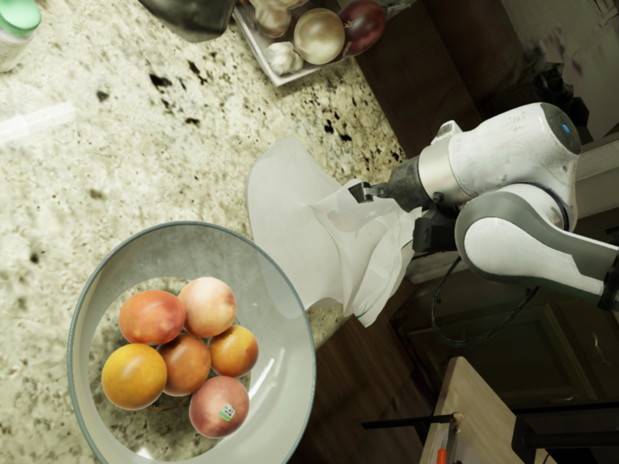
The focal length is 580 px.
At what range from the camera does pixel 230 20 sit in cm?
90.2

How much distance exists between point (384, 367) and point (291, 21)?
5.232 ft

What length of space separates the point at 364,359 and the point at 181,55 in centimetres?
162.4

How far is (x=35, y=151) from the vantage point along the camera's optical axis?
63.5cm

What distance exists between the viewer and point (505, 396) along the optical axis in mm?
2079

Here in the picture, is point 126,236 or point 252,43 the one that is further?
point 252,43

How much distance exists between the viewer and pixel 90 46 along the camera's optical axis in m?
0.720

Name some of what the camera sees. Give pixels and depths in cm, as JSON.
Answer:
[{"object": "orange peach", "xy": [150, 313], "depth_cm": 58.1}, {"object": "round pinkish fruit", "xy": [214, 412], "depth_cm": 60.7}, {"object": "garlic bulb", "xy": [292, 61], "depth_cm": 89.6}, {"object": "onion", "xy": [317, 36], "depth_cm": 90.3}]

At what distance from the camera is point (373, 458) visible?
209.4 cm

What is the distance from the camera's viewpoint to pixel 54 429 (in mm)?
568

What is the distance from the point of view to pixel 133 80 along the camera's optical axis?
749 millimetres

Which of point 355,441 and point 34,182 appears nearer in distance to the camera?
point 34,182

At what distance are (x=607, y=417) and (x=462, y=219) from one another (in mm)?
1547

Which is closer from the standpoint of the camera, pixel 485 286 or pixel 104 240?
pixel 104 240

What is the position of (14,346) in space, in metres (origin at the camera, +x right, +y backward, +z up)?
(-0.289, -0.565, -0.112)

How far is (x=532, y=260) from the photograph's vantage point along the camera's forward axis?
598 millimetres

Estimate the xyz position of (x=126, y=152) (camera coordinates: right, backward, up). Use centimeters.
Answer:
(-22.6, -71.1, 9.8)

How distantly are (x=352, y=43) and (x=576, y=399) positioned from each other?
151.1 cm
